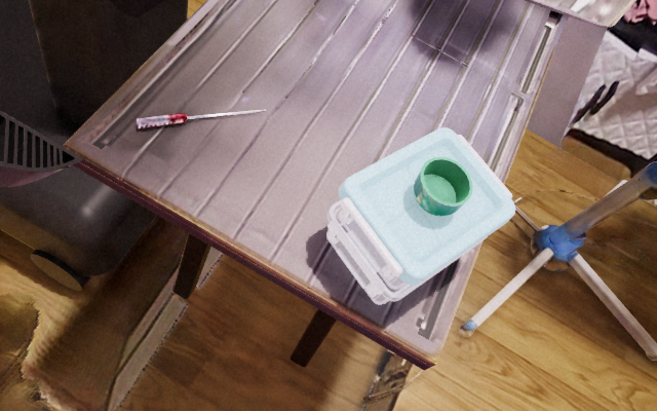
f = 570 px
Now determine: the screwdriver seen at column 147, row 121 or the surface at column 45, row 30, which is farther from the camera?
the surface at column 45, row 30
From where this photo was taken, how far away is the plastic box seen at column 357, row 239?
roughly 0.441 m
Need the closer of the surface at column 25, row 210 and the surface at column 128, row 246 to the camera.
the surface at column 25, row 210
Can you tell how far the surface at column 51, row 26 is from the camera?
roughly 0.707 m
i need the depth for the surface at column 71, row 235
roughly 0.832 m
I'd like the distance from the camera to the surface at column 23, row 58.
roughly 0.919 m
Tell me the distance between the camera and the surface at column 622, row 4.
roughly 0.690 m
